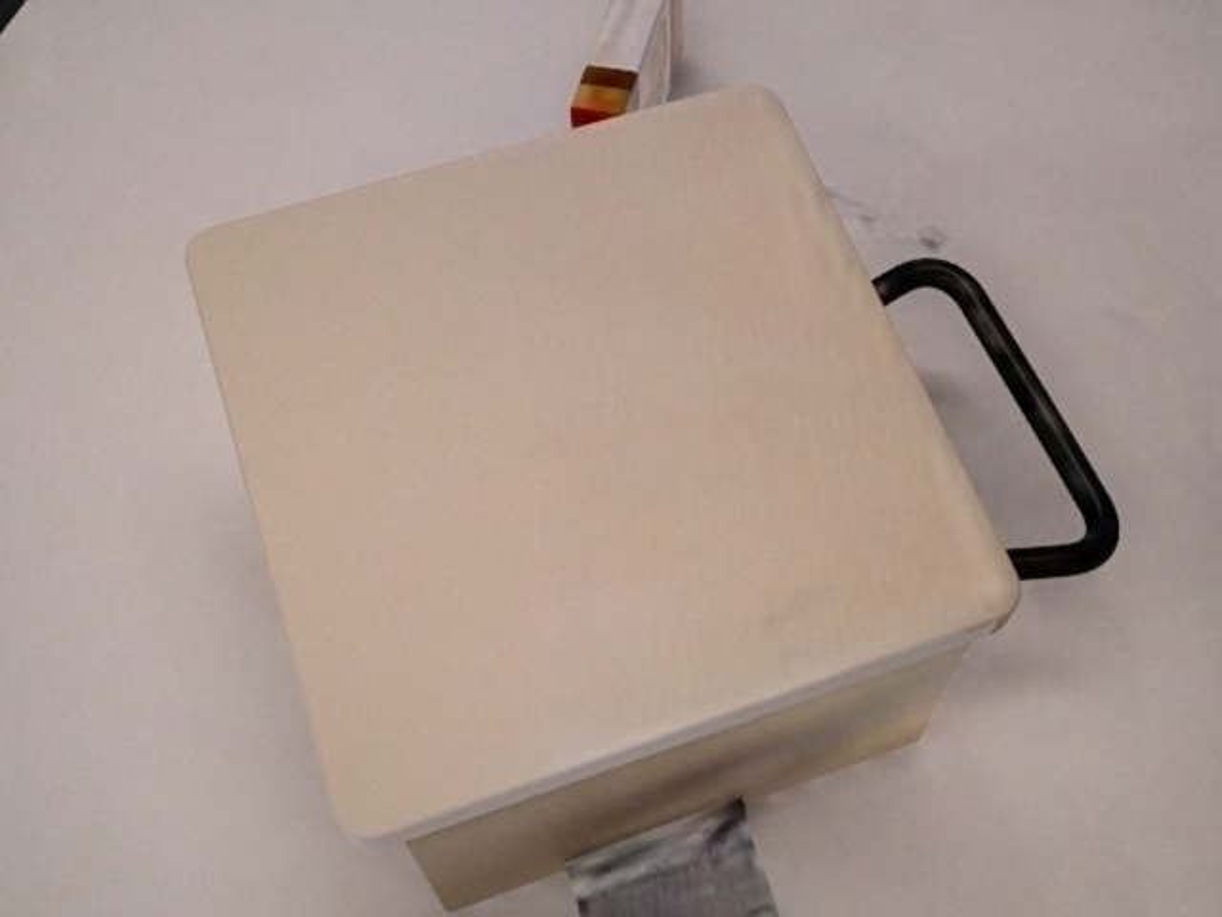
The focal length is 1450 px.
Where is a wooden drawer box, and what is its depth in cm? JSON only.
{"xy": [589, 593], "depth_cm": 29.9}
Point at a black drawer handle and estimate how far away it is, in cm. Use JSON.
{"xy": [972, 304], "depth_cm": 40.3}
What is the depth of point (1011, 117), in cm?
48.9
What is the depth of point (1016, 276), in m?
0.460
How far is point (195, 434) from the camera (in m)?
0.438
